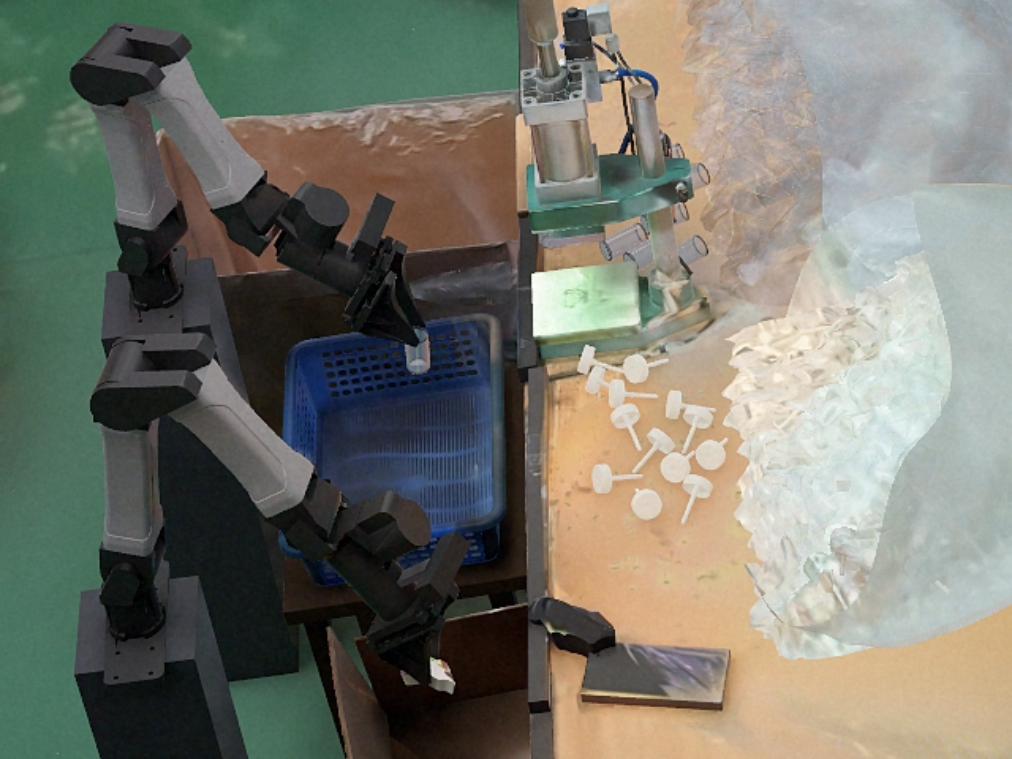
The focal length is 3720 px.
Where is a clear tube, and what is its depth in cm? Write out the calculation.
Pixel: (418, 359)
Endpoints: (417, 327), (417, 374)
Span in pixels = 374 − 327 = 47 px
True span ≈ 5.9 cm
Depth = focal length × true span ÷ span in pixels = 3720 × 5.9 ÷ 47 = 467.0 cm
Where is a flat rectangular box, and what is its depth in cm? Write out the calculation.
Pixel: (658, 687)
Endpoints: (585, 671), (727, 680)
Span in pixels = √((727 − 585)² + (680 − 671)²) = 142 px
True span ≈ 15.9 cm
Depth = focal length × true span ÷ span in pixels = 3720 × 15.9 ÷ 142 = 416.5 cm
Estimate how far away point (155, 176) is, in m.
4.61
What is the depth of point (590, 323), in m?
4.52
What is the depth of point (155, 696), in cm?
426.9
